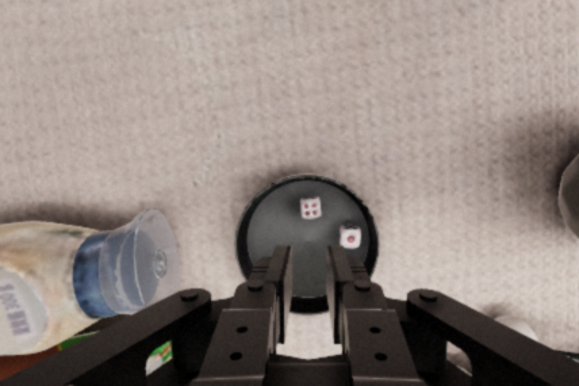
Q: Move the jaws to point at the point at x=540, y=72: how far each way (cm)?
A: right 13.3 cm; up 9.0 cm
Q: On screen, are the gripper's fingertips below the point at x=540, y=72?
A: yes
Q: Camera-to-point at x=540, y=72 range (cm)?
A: 20.8 cm
